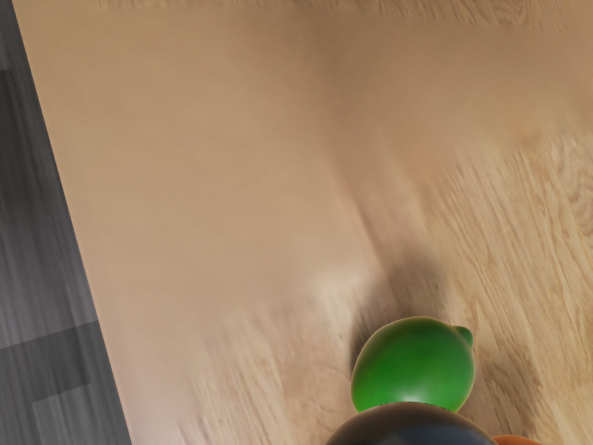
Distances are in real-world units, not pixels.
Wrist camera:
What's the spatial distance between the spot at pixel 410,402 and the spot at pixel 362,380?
Around 18.5 centimetres.
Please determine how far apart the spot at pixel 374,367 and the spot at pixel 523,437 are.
roughly 11.7 centimetres
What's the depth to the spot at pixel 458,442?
I'd estimate 12.0 centimetres.
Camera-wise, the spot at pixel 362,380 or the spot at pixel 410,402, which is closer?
That's the spot at pixel 410,402.
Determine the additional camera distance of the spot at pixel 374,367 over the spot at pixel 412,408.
The spot at pixel 374,367 is 17.9 centimetres farther back.
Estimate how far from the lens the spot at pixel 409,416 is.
Close to 12.7 centimetres.
